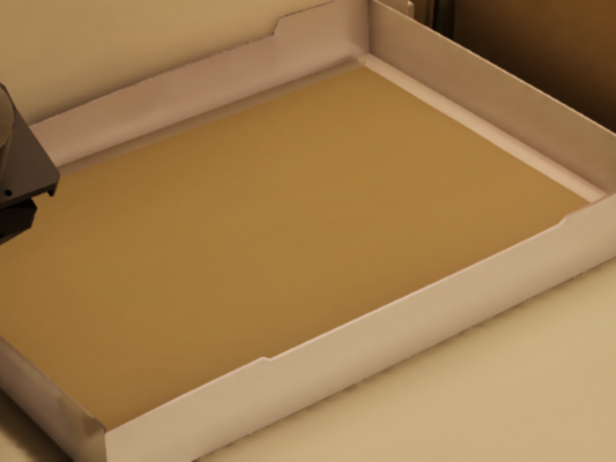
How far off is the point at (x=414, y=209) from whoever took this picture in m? The depth is 1.17 meters.
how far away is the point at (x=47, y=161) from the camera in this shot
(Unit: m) Roughly 1.00 meters.
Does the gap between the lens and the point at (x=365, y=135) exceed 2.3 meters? no
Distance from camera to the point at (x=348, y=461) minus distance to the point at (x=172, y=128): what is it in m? Estimated -0.27 meters.
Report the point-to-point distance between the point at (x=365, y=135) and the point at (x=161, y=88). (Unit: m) Around 0.14 meters, point to point.
